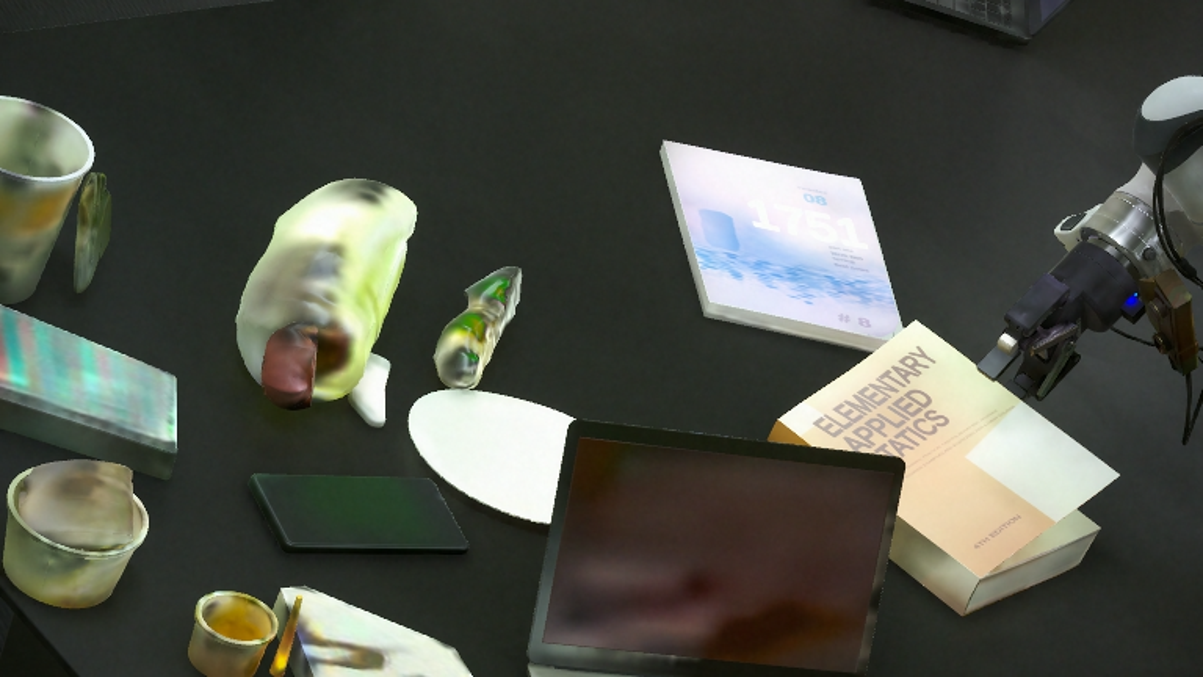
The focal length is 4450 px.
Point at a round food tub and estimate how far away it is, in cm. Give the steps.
Pixel: (74, 516)
Edge pixels: (72, 607), (80, 459)
Span in the image = √((80 - 72)² + (607 - 459)²) = 148 px
Actual span ≈ 12.1 cm
Depth = focal length · actual span / span in the image = 4450 · 12.1 / 148 = 363.8 cm
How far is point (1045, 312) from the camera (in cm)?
394.6
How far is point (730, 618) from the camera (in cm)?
368.4
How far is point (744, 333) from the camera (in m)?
4.182
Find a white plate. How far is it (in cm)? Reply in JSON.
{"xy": [448, 436], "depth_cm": 388.0}
